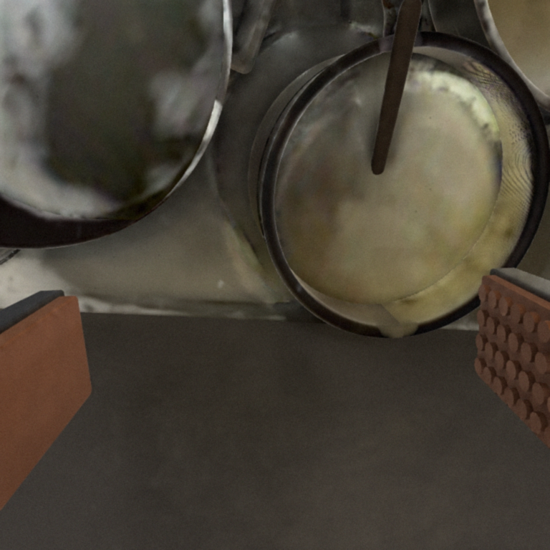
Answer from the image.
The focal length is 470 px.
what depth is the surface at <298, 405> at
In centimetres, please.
34.5 centimetres, roughly.
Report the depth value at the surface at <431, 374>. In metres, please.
It's about 0.417 metres away.
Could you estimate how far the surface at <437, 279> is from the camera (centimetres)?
Depth: 41.8 centimetres.
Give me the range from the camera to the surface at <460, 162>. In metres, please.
0.383 metres.
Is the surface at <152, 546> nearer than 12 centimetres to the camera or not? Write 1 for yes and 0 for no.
0
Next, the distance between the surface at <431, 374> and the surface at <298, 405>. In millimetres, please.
Approximately 141 millimetres.
